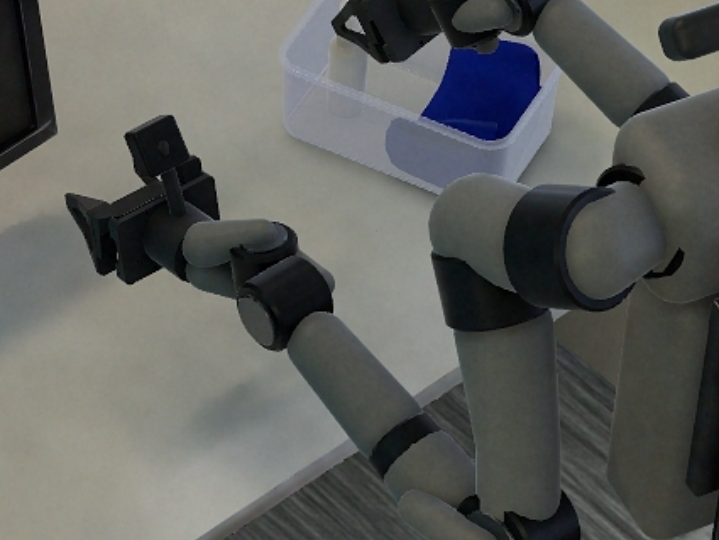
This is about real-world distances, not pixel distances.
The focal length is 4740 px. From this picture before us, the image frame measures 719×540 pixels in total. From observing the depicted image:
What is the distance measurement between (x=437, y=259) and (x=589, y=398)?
1.463 metres

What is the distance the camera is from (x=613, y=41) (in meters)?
4.045

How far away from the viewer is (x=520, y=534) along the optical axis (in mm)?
3751

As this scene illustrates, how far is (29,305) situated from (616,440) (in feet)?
1.994

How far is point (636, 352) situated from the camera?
3772 millimetres

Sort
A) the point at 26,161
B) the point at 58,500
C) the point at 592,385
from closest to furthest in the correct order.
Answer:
the point at 58,500 < the point at 26,161 < the point at 592,385

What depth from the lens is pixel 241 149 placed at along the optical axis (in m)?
4.336

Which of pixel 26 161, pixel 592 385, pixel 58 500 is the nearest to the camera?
pixel 58 500

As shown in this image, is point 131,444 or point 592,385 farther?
point 592,385

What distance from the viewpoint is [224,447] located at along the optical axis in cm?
409.2

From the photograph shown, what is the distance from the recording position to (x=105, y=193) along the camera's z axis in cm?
429.1

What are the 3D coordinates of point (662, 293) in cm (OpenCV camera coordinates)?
(23.4, 1.8, 366.8)

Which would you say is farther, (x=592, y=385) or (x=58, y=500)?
(x=592, y=385)

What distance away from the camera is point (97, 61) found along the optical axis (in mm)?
4405

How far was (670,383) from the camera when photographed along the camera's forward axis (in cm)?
373.9

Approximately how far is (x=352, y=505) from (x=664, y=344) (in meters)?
1.339

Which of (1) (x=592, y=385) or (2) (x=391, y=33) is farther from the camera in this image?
(1) (x=592, y=385)

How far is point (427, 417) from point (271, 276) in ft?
0.574

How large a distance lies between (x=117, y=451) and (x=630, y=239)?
666mm

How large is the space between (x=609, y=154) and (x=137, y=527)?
0.622 metres

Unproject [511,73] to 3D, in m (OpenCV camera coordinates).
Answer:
(0.139, -0.179, 4.338)

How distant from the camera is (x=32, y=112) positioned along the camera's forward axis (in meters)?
4.177

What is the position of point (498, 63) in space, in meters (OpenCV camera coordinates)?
(0.127, -0.189, 4.341)
